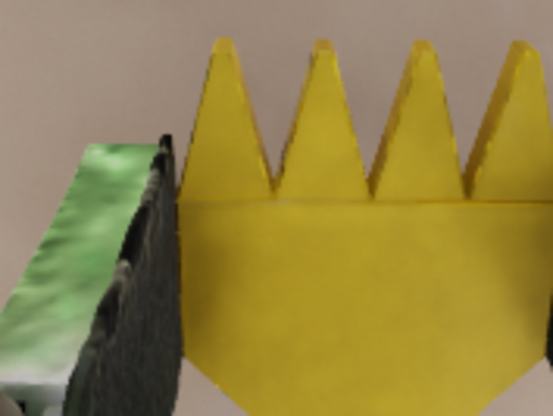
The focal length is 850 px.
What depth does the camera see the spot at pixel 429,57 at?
7.6 centimeters
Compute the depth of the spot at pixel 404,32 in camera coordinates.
15.5 centimeters
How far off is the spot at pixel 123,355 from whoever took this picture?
6.2 centimeters
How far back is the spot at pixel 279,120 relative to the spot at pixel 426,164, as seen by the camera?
8.3 centimeters
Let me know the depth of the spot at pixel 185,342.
9.0 centimeters
